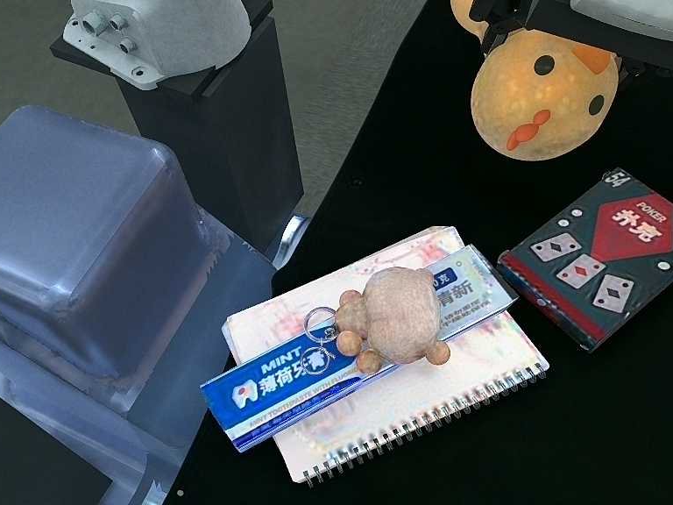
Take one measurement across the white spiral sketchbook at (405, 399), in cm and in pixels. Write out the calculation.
True size ≈ 20.7 cm
Opposite edges: (284, 457), (530, 341)
Apparent size = sqrt((530 - 284)^2 + (457 - 341)^2) = 272 px
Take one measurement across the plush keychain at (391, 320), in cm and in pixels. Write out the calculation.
True size ≈ 9.8 cm
Opposite edges: (311, 339), (440, 310)
Apparent size = sqrt((440 - 311)^2 + (339 - 310)^2) = 132 px
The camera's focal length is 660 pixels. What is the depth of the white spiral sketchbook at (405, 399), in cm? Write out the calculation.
Depth = focal length * true size / apparent size = 660 * 20.7 / 272 = 50.2 cm
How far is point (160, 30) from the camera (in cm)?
67.4
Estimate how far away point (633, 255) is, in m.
0.528
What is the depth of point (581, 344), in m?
0.506
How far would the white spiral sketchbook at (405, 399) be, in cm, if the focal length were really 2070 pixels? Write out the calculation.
Depth = focal length * true size / apparent size = 2070 * 20.7 / 272 = 157.5 cm
